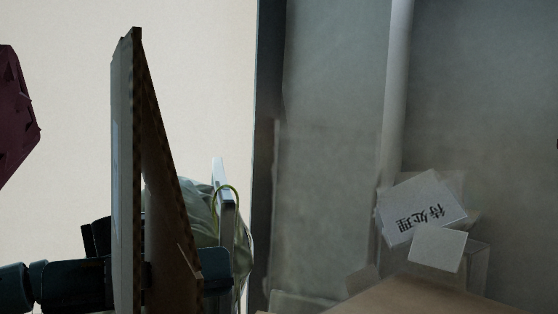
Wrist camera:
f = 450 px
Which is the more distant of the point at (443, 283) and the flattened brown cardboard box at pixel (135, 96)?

The point at (443, 283).

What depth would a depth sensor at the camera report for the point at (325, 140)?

~123.5 cm.

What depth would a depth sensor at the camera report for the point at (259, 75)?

~130.2 cm.

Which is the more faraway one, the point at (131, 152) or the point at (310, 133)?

The point at (310, 133).

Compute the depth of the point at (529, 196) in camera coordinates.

~99.8 cm.

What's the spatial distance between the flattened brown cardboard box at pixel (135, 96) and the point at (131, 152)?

~2.0 cm.

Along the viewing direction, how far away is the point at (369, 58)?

~113.1 cm.

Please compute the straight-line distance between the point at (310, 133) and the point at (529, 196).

~56.1 cm.

